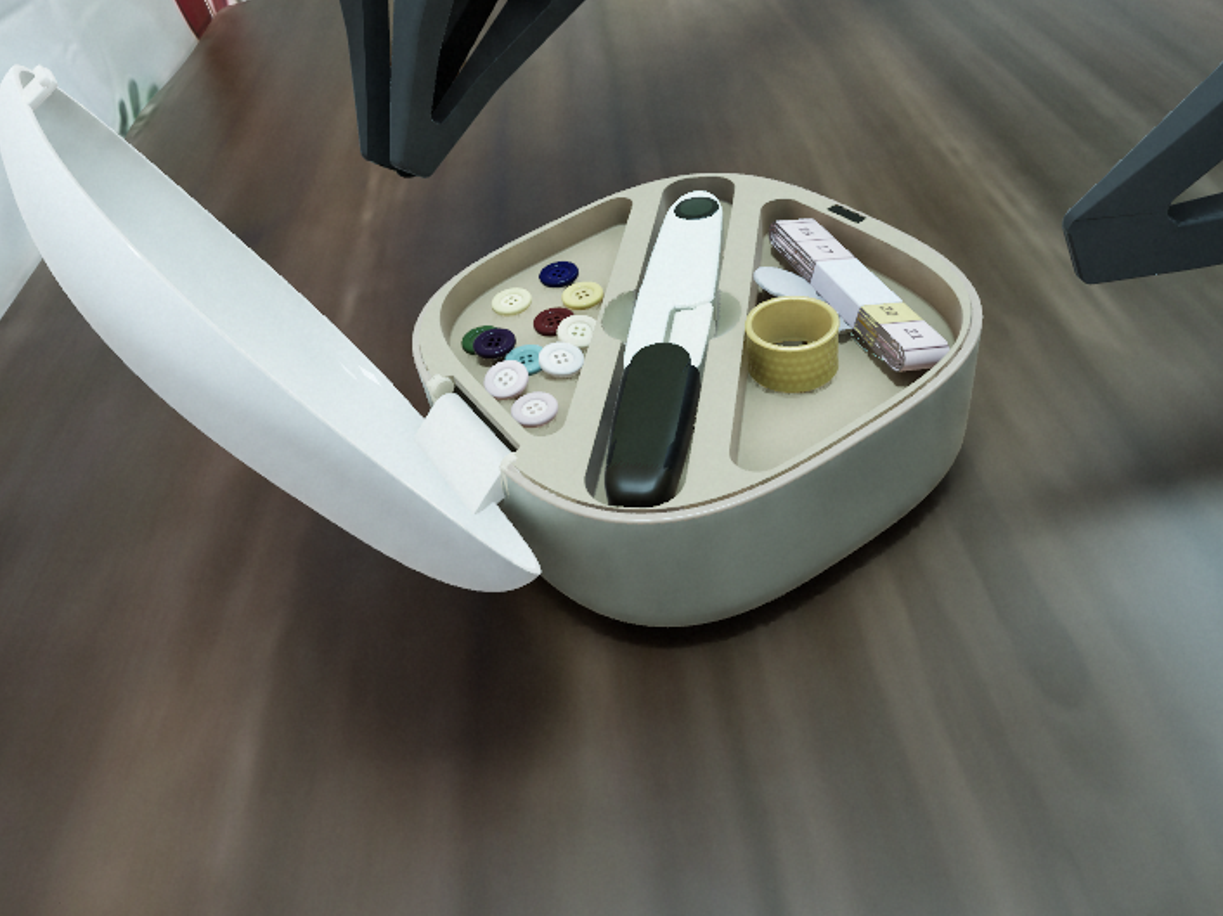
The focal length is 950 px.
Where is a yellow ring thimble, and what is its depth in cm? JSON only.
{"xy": [783, 361], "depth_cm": 20.3}
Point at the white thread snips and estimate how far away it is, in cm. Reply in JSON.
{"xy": [683, 276], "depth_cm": 23.3}
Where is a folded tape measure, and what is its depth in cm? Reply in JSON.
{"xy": [795, 245], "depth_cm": 23.7}
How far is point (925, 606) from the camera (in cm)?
20.0
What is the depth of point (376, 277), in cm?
35.1
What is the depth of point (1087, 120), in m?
0.329
